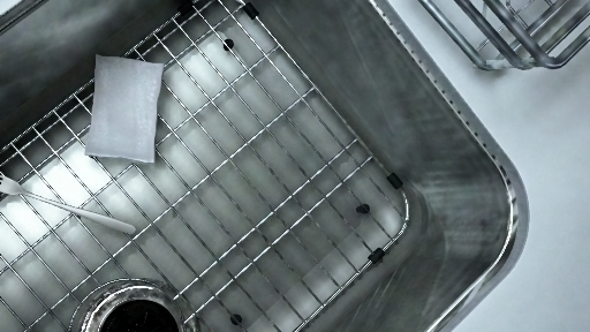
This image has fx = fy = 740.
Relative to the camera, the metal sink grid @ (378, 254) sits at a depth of 82.4 cm.
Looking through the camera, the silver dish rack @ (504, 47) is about 54.6 cm away.
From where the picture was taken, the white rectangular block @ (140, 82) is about 77.0 cm away.
